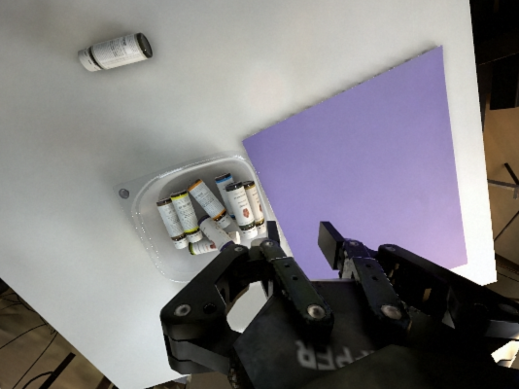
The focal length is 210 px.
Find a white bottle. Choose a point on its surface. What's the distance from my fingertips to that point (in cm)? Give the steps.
Where the fingertips would meet: at (297, 231), depth ≈ 17.1 cm
White bottle: at (182, 207), depth ≈ 29.2 cm
Ahead = object depth - fingertip depth = 29.2 - 17.1 = 12.1 cm
Right of the fingertips ≈ -13.9 cm
Down from the fingertips ≈ -2.1 cm
Straight-line distance = √(ahead² + right² + down²) = √(12.1² + (-13.9)² + (-2.1)²) = 18.5 cm
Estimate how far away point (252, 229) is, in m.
0.281
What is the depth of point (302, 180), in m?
0.299
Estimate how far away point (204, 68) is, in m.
0.256
